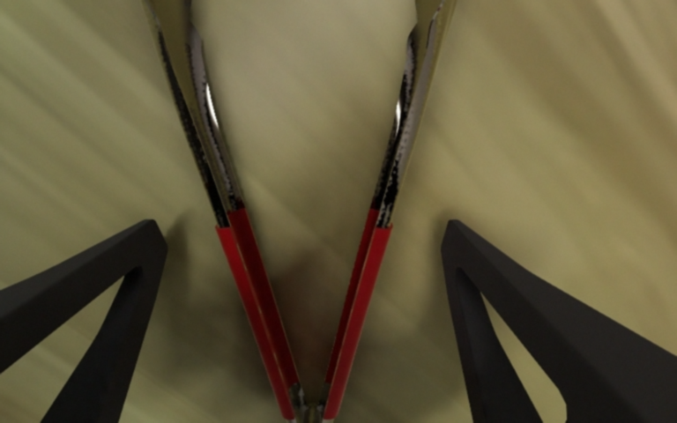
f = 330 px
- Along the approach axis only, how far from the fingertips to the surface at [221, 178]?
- Roughly 17 millimeters ahead of the tips.
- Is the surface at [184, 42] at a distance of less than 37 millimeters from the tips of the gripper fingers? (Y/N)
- N.
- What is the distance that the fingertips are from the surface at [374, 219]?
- Looks like 28 millimeters.
